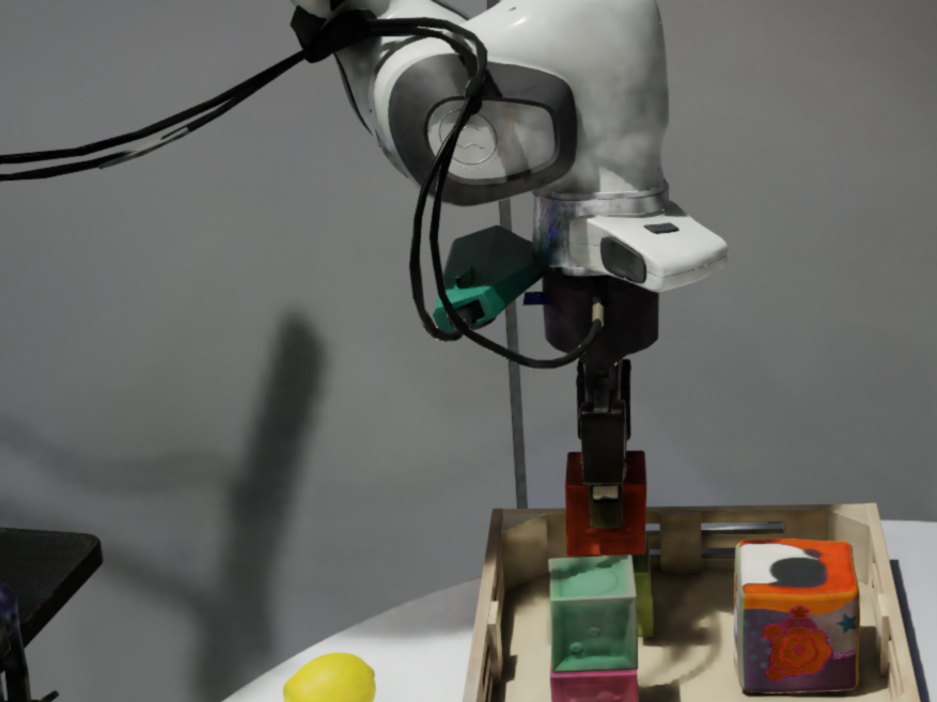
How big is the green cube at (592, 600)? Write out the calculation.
Real size ≈ 7.3 cm
Endpoints: (591, 556), (595, 670)
Size in pixels = √((595 − 591)² + (670 − 556)²) = 114 px
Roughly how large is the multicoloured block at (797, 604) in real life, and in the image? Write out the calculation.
Real size ≈ 10.2 cm
Endpoints: (797, 539), (797, 692)
Size in pixels = 692 − 539 = 153 px
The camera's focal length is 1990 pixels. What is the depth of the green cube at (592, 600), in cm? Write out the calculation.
Distance from the camera = focal length × real size / size in pixels = 1990 × 7.3 / 114 = 127.4 cm
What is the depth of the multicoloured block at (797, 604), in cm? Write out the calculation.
Distance from the camera = focal length × real size / size in pixels = 1990 × 10.2 / 153 = 132.7 cm
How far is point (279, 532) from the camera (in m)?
2.235
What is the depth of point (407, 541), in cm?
221.3
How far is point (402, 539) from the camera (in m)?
2.212
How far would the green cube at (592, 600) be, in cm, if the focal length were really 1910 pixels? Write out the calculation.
Distance from the camera = focal length × real size / size in pixels = 1910 × 7.3 / 114 = 122.3 cm
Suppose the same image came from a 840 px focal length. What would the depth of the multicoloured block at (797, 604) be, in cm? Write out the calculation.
Distance from the camera = focal length × real size / size in pixels = 840 × 10.2 / 153 = 56.0 cm
